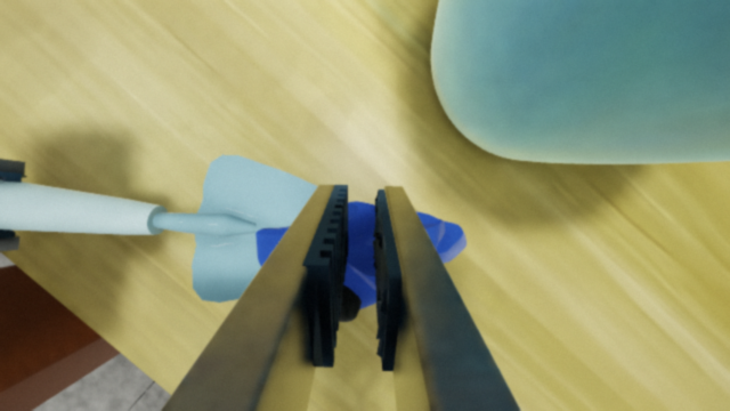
the surface at <289, 193> or the surface at <551, 104> nearer to camera
1. the surface at <551, 104>
2. the surface at <289, 193>
1
the surface at <447, 88> or the surface at <639, 75> nearer to camera
1. the surface at <447, 88>
2. the surface at <639, 75>
2
the surface at <566, 47> or the surface at <233, 256> nearer to camera
1. the surface at <233, 256>
2. the surface at <566, 47>
2
20 centimeters: is the surface at <169, 222> farther than that from the camera?
1. No
2. Yes
1
What's the as-the-crow-flies distance from the surface at <169, 222> to the surface at <289, 193>?
1. 5.5 centimeters
2. 10.1 centimeters
1
